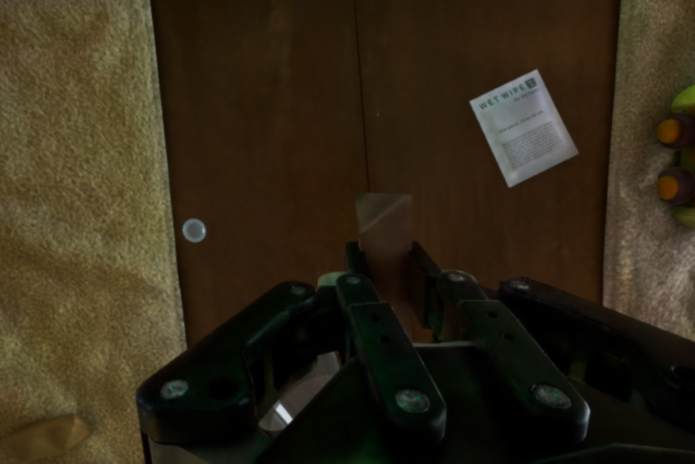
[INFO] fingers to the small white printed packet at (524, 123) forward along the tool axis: 158 millimetres
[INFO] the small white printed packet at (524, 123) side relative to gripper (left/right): Right
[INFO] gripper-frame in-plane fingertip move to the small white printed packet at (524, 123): 147 millimetres to the right and 54 millimetres up
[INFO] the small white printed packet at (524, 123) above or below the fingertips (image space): Above
